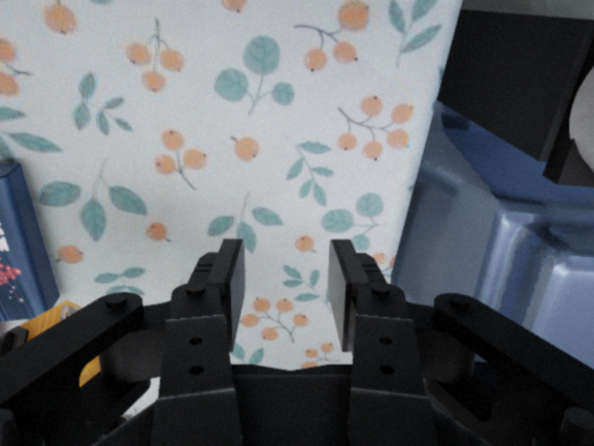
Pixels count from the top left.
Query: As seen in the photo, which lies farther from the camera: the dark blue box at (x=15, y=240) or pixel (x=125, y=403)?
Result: The dark blue box at (x=15, y=240)
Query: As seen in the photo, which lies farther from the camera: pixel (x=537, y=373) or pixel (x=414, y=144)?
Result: Pixel (x=414, y=144)
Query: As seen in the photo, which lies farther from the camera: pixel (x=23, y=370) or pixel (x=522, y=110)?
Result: Pixel (x=522, y=110)
